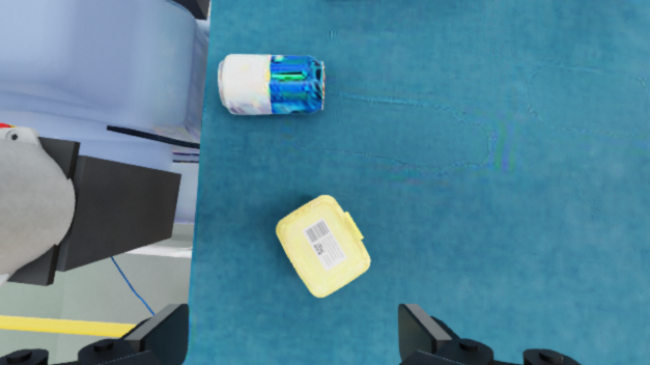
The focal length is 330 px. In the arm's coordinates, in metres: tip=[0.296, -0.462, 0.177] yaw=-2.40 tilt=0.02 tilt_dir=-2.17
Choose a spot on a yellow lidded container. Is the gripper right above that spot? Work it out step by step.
Yellow lidded container: pixel (339, 252)
Spot straight below the gripper: (297, 250)
Error right in the image ≈ 0.042 m
Error up in the image ≈ -0.002 m
Image right, in the arm's axes = (cos(yaw), sin(yaw)) = (cos(-2.40), sin(-2.40)) = (-0.737, -0.675)
Image up, in the arm's axes = (-sin(yaw), cos(yaw)) = (0.675, -0.737)
Move = error right × image right + error up × image up = 0.042 × (-0.737, -0.675) + (-0.002) × (0.675, -0.737) = (-0.032, -0.027) m
New position = tip + move = (0.296, -0.462) + (-0.032, -0.027) = (0.264, -0.489) m
Distance to move = √((-0.032)² + (-0.027)²) = 0.042 m
Lined up (within 0.02 m)? 0.042 ≥ 0.02, so no
